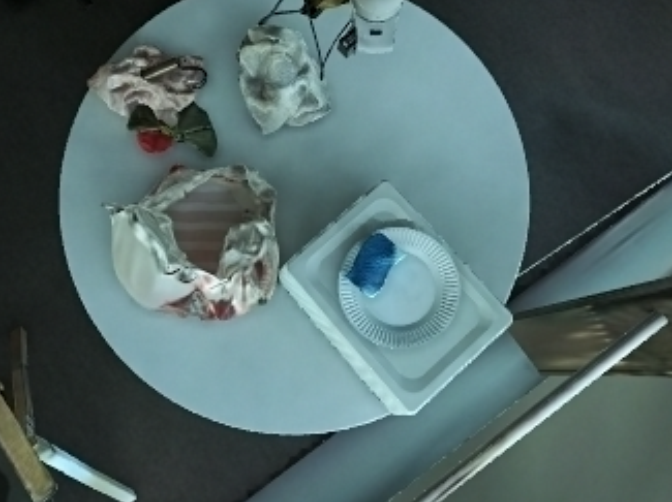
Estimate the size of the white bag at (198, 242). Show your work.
Actual size: about 32.4 cm
Opposite edges: (112, 248), (275, 237)
Size in pixels = sqrt((275 - 112)^2 + (248 - 237)^2) = 163 px
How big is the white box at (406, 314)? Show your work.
Actual size: about 35.6 cm
Opposite edges: (326, 227), (458, 371)
Size in pixels = sqrt((458 - 326)^2 + (371 - 227)^2) = 195 px
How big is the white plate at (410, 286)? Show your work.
Actual size: about 22.2 cm
Opposite edges: (355, 244), (442, 331)
Size in pixels = sqrt((442 - 355)^2 + (331 - 244)^2) = 123 px
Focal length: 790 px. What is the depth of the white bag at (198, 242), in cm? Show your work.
Distance from the camera = focal length * actual size / size in pixels = 790 * 32.4 / 163 = 157.0 cm
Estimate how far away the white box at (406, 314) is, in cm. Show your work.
Distance from the camera = focal length * actual size / size in pixels = 790 * 35.6 / 195 = 144.2 cm
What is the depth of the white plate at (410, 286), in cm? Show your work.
Distance from the camera = focal length * actual size / size in pixels = 790 * 22.2 / 123 = 142.6 cm
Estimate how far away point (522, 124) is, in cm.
249.2
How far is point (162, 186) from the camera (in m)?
1.67
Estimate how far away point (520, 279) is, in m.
2.38
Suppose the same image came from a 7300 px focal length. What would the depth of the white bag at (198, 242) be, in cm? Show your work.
Distance from the camera = focal length * actual size / size in pixels = 7300 * 32.4 / 163 = 1451.0 cm
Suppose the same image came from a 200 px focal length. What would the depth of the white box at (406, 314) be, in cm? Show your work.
Distance from the camera = focal length * actual size / size in pixels = 200 * 35.6 / 195 = 36.5 cm
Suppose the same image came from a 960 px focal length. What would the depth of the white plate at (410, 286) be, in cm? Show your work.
Distance from the camera = focal length * actual size / size in pixels = 960 * 22.2 / 123 = 173.3 cm
